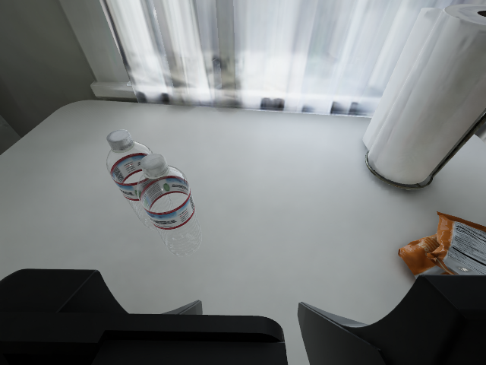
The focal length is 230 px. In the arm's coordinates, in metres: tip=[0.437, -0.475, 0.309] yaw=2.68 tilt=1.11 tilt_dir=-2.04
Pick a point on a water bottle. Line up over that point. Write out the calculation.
Water bottle: at (183, 231)
Going straight down, the gripper lands at: (247, 347)
Offset right in the image ≈ -0.091 m
Offset up in the image ≈ 0.125 m
Image right, in the arm's axes = (cos(yaw), sin(yaw)) = (cos(2.68), sin(2.68)) = (-0.895, 0.445)
Image up, in the arm's axes = (-sin(yaw), cos(yaw)) = (-0.445, -0.895)
Move = offset right × image right + offset up × image up = -0.091 × (-0.895, 0.445) + 0.125 × (-0.445, -0.895) = (0.026, -0.152) m
Goal = tip + move = (0.437, -0.475) + (0.026, -0.152) = (0.463, -0.627) m
Distance to move = √(0.026² + (-0.152)²) = 0.154 m
Already lined up (within 0.02 m)? 0.154 ≥ 0.02, so no
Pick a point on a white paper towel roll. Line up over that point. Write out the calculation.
White paper towel roll: at (454, 87)
Going straight down, the gripper lands at: (247, 347)
Offset right in the image ≈ 0.299 m
Offset up in the image ≈ 0.290 m
Image right, in the arm's axes = (cos(yaw), sin(yaw)) = (cos(2.68), sin(2.68)) = (-0.895, 0.445)
Image up, in the arm's axes = (-sin(yaw), cos(yaw)) = (-0.445, -0.895)
Move = offset right × image right + offset up × image up = 0.299 × (-0.895, 0.445) + 0.290 × (-0.445, -0.895) = (-0.397, -0.126) m
Goal = tip + move = (0.437, -0.475) + (-0.397, -0.126) = (0.040, -0.601) m
Distance to move = √((-0.397)² + (-0.126)²) = 0.417 m
Already lined up (within 0.02 m)? 0.417 ≥ 0.02, so no
